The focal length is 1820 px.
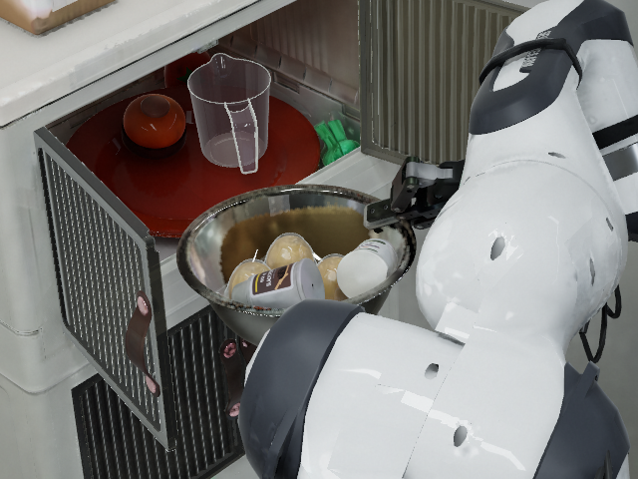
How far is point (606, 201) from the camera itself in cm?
106.9

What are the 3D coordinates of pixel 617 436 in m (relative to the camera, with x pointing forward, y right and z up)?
(0.958, 0.157, -0.104)

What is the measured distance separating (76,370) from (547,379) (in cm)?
70.4

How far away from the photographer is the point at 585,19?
126.3 centimetres

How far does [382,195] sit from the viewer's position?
5.961 ft

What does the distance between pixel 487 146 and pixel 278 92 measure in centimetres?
79.0

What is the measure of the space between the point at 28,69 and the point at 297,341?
1.896 feet

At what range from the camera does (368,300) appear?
146.6 cm

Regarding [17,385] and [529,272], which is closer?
[529,272]

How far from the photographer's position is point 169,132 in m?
1.817

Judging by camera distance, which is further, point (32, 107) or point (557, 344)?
point (32, 107)

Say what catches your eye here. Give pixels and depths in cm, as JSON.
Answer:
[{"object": "clear container", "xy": [223, 136], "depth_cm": 178.6}, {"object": "round orange toy", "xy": [142, 123], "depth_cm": 181.3}]

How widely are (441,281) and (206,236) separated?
58.2 cm

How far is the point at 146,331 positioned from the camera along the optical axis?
135.4 centimetres

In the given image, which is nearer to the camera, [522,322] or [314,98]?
[522,322]

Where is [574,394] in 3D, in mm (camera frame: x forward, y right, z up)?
(959, 135, -82)

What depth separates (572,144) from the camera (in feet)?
3.623

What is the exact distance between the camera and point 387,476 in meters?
0.945
